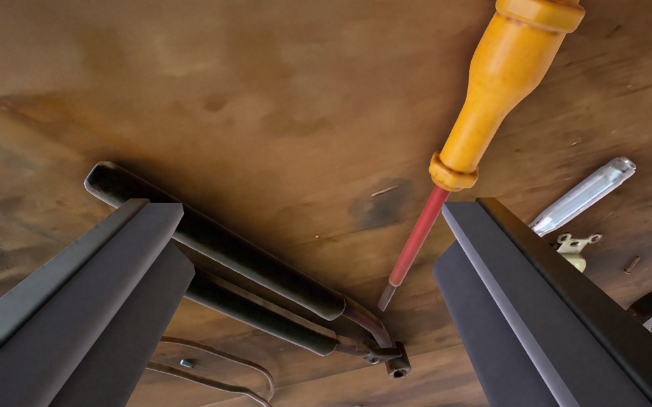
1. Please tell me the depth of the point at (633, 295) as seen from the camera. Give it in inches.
Roughly 12.7 inches
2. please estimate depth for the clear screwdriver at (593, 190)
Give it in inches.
Roughly 8.5 inches
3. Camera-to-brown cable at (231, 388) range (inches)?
Roughly 9.8 inches
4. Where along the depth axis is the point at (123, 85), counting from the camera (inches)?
Roughly 6.0 inches
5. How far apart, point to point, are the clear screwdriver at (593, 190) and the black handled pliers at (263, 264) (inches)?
Roughly 7.8 inches
